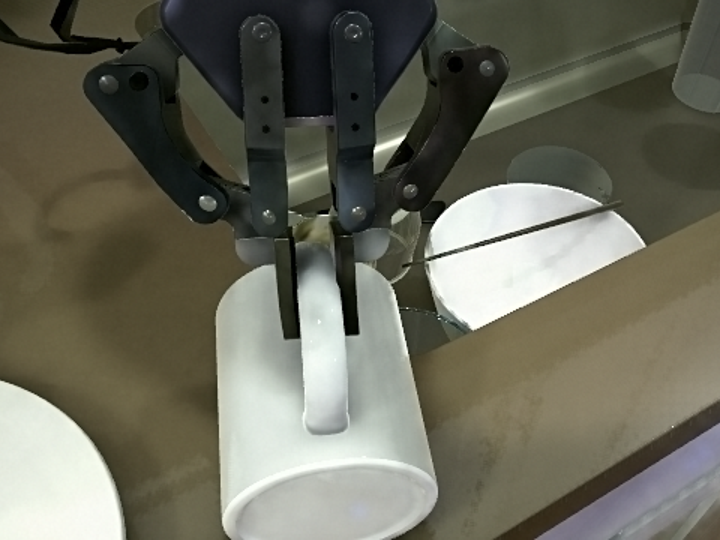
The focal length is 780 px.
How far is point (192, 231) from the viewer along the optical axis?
44.9 cm

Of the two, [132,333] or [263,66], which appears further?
[132,333]

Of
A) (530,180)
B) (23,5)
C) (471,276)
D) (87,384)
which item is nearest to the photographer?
(87,384)

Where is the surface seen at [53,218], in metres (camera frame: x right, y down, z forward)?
(-0.175, -0.030, 0.454)

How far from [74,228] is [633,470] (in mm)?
328

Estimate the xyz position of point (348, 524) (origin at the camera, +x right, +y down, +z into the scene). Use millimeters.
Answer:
(-4, 100, 310)

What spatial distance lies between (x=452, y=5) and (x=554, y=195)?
9.43 inches

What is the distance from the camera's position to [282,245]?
26.0cm

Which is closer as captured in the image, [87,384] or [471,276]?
[87,384]

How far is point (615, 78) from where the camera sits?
0.929 meters

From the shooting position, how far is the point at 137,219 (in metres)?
0.455

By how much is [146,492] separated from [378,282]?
13.7 cm

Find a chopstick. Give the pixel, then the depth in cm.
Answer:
(489, 242), 60.8 cm

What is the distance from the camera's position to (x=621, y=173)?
0.820 meters

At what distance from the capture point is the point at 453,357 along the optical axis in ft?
1.297

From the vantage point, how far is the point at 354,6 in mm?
241

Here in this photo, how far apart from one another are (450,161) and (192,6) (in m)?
0.093

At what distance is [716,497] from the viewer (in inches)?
26.25
